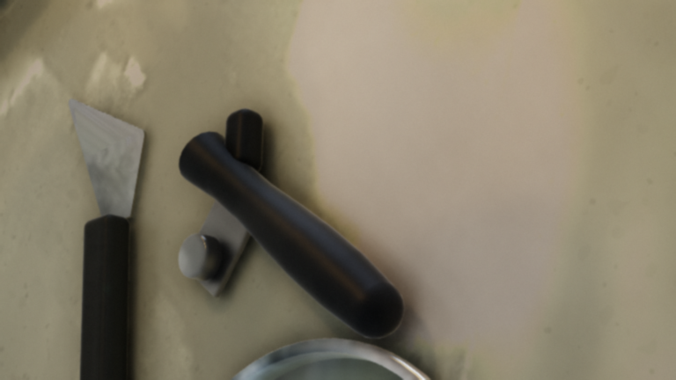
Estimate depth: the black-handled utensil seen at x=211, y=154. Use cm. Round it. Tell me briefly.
64 cm from the camera.
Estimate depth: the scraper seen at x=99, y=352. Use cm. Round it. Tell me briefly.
67 cm from the camera.
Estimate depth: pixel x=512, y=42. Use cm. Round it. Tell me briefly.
57 cm from the camera.
